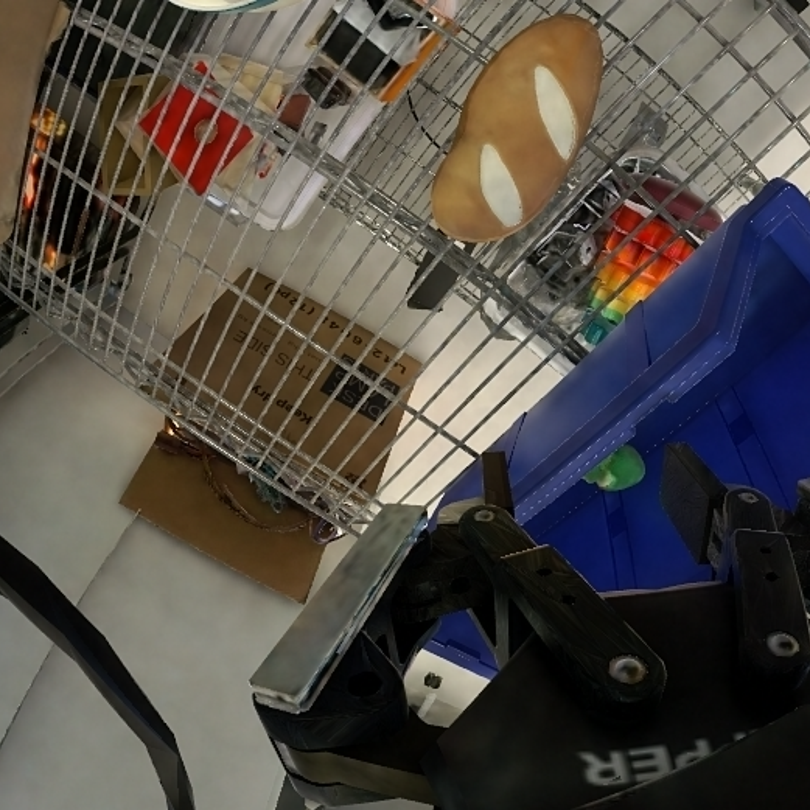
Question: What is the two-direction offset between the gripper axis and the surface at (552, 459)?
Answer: 3 millimetres right, then 32 millimetres down.

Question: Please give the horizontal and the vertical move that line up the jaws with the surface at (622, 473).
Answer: 69 millimetres right, then 86 millimetres down.

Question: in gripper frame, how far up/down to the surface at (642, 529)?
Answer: 121 millimetres down.

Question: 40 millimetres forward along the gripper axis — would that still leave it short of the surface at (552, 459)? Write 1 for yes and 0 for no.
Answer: 1

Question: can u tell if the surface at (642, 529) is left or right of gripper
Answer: Right.

